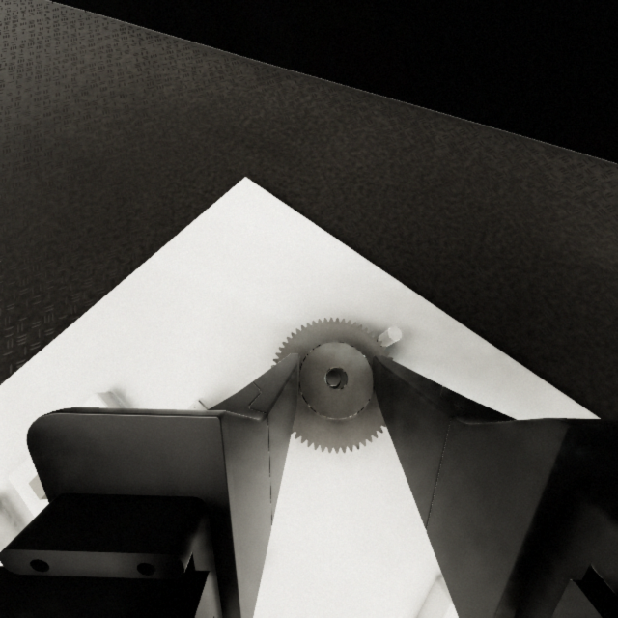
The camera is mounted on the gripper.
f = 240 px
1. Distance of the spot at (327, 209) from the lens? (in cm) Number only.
18.0
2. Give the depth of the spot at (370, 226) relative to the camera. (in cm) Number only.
17.4
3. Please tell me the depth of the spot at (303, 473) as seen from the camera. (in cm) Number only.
11.9
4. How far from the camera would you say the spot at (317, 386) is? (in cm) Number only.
10.2
